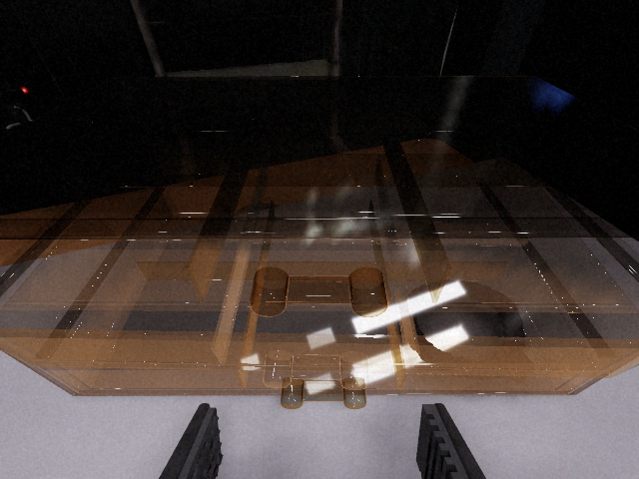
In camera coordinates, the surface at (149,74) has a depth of 157.2 cm.
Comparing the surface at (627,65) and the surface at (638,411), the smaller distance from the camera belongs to the surface at (638,411).
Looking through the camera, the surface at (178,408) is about 13.9 cm away.
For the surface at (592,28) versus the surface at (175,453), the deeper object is the surface at (592,28).
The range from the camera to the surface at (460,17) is 100.3 cm.
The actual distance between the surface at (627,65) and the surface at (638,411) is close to 111.3 cm.
